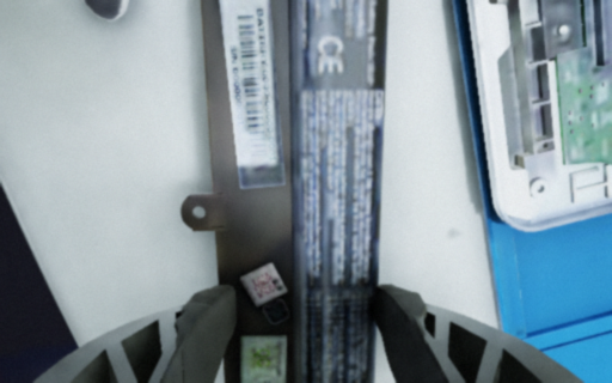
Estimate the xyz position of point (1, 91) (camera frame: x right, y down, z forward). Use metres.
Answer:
(-0.084, -0.028, 0.124)

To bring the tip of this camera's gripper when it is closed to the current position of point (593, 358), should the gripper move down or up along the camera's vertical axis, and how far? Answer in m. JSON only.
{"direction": "down", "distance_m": 0.025}

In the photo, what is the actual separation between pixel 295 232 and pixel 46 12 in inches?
3.48

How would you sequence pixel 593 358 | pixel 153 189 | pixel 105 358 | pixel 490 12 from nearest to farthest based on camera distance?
pixel 105 358 < pixel 490 12 < pixel 153 189 < pixel 593 358

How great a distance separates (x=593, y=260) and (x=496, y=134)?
62 mm

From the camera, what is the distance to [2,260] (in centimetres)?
37.2

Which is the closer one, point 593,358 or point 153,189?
point 153,189

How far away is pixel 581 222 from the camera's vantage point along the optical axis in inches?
5.59

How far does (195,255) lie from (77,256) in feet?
0.12

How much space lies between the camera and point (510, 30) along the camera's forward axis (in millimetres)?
120

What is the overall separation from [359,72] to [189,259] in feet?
0.26

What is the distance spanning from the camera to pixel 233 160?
0.10 metres

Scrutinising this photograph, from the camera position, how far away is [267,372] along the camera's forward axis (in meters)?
0.12

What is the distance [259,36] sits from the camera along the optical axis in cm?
9.9

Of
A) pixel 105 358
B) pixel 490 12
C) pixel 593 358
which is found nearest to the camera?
pixel 105 358

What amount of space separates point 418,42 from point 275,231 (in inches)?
2.65

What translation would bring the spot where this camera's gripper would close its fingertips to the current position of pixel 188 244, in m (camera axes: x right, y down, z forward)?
(-0.034, -0.016, 0.021)

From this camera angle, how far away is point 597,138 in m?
0.12

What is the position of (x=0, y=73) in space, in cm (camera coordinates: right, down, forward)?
(-8.3, -3.2, 12.2)

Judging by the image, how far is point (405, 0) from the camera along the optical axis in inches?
4.86

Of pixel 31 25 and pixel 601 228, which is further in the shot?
pixel 601 228

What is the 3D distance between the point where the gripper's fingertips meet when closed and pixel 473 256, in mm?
65

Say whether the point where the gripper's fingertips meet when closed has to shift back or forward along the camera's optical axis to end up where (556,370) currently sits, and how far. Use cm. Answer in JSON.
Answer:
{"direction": "back", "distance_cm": 5.0}

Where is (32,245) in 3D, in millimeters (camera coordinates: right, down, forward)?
(-84, 17, 138)

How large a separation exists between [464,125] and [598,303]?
78mm

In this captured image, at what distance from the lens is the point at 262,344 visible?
11.7 centimetres
